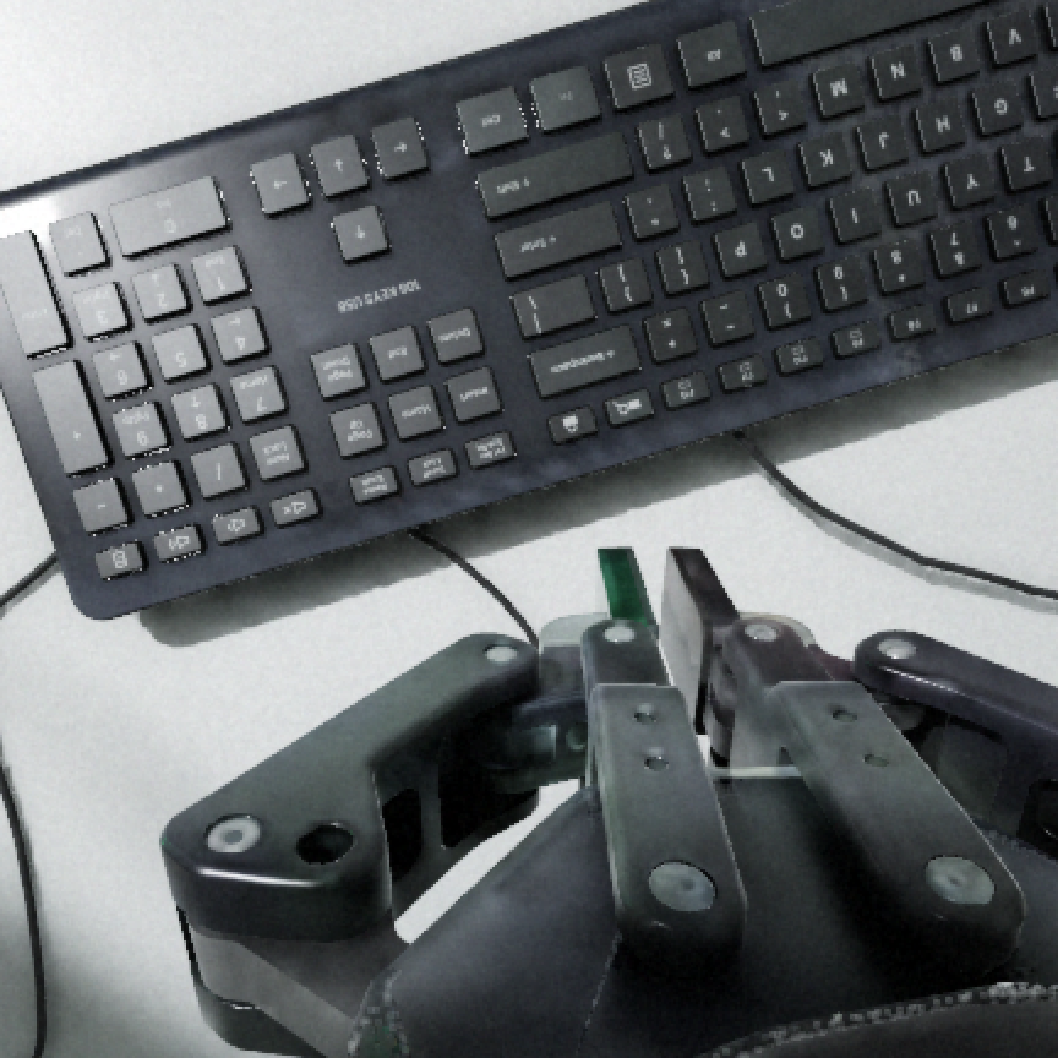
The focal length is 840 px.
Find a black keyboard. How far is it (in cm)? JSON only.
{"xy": [664, 300], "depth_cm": 27.0}
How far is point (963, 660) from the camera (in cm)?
12.0
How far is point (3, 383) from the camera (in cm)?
26.6
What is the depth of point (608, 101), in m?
0.265
